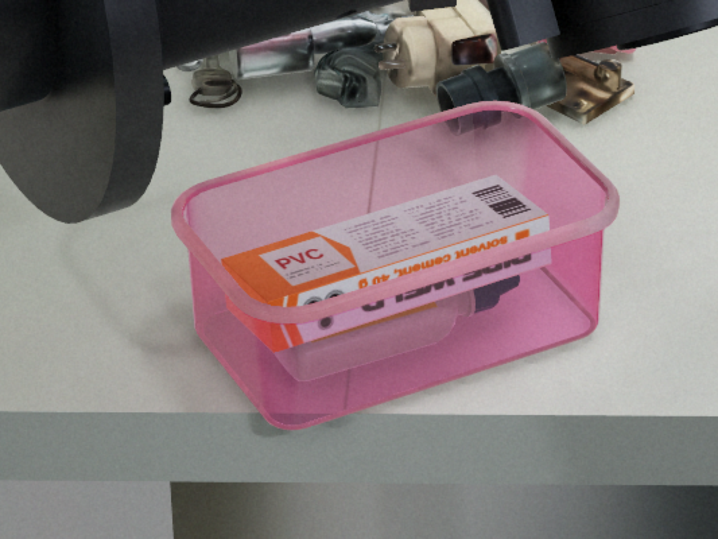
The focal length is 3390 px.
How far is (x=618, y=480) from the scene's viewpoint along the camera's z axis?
154.5cm

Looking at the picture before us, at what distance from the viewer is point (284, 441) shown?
1538mm

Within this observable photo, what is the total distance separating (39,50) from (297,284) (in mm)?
547

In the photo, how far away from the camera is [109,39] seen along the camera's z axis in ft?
3.090

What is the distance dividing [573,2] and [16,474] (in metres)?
0.563

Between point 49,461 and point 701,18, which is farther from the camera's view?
point 49,461

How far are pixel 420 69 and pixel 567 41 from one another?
649 millimetres

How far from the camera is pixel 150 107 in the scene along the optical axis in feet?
3.150

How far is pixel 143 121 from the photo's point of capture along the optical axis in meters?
0.963

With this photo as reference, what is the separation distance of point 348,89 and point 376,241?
20.3cm

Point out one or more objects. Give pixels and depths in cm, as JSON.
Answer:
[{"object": "box", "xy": [520, 284], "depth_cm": 152.8}, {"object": "key", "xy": [212, 73], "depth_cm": 176.1}]

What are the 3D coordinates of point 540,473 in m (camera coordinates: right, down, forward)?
(0.083, 0.093, 1.544)

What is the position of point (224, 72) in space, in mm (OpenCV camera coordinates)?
(-70, -102, 1762)

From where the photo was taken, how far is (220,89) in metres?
1.748

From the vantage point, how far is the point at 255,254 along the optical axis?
154.7 centimetres

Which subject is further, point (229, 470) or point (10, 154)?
point (229, 470)

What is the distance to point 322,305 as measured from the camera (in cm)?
147.2

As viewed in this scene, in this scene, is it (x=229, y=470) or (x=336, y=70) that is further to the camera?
(x=336, y=70)
